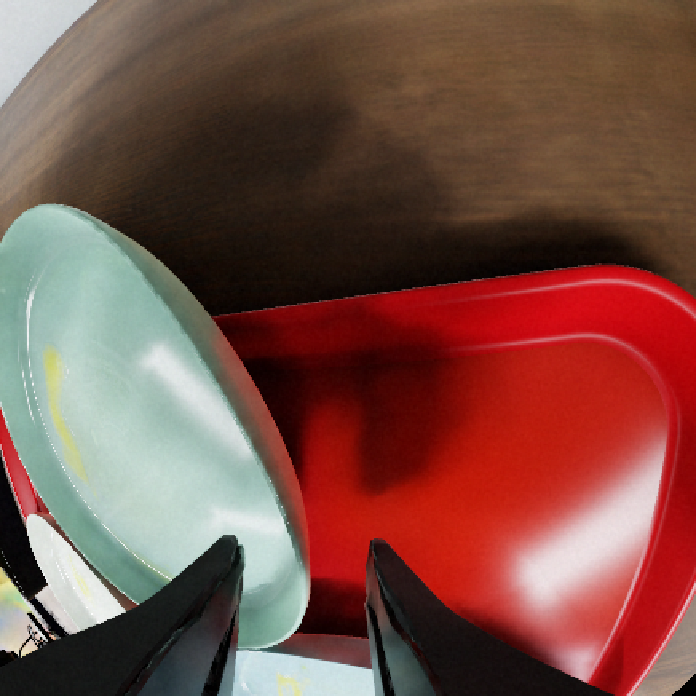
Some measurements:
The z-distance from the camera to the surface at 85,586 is 19.1 cm.
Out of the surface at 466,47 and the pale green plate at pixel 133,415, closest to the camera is the surface at 466,47.
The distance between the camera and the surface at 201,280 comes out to 11.1 cm.
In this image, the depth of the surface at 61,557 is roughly 20.1 cm.
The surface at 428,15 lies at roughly 7.3 cm from the camera.
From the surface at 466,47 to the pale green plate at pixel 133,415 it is 15.8 cm.
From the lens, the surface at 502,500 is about 8.6 cm away.
